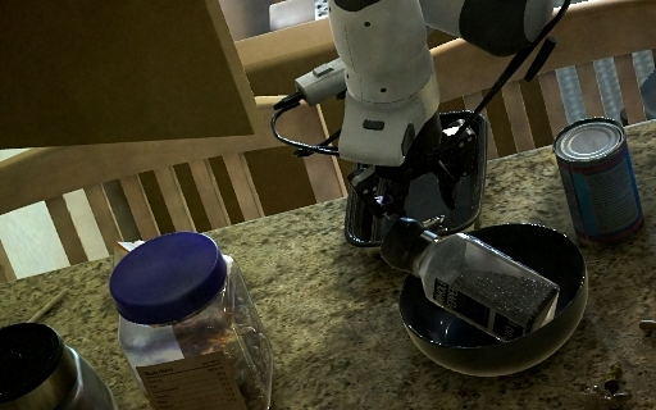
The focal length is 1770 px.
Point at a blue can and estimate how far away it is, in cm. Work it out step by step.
Location: (601, 140)
Endpoints: (583, 119), (616, 244)
Span in the image = √((616 - 583)² + (244 - 119)²) = 129 px
Actual span ≈ 13.3 cm
Depth = focal length × actual span / span in the image = 1770 × 13.3 / 129 = 182.5 cm
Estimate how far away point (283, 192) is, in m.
3.014
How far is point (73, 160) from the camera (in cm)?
215.1
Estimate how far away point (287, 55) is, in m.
2.865
